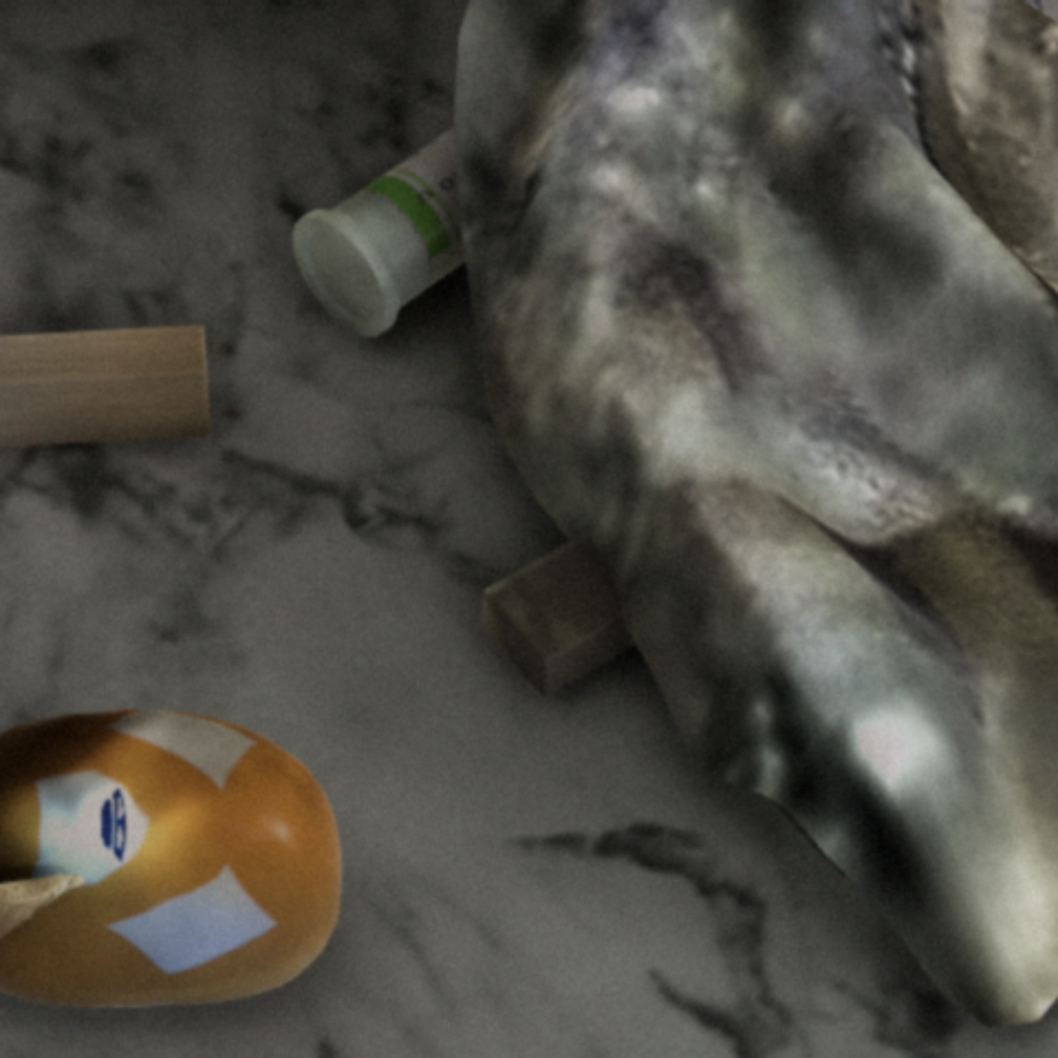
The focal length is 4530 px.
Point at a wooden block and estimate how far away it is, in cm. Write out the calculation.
Location: (585, 624)
Edges: (502, 650), (614, 586)
Size in pixels = √((614 − 502)² + (650 − 586)²) = 129 px
Actual size ≈ 3.0 cm
Depth = focal length × actual size ÷ size in pixels = 4530 × 3.0 ÷ 129 = 105.3 cm
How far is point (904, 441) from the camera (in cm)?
104.8
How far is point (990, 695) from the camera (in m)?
1.00
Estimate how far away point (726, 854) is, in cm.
101.8
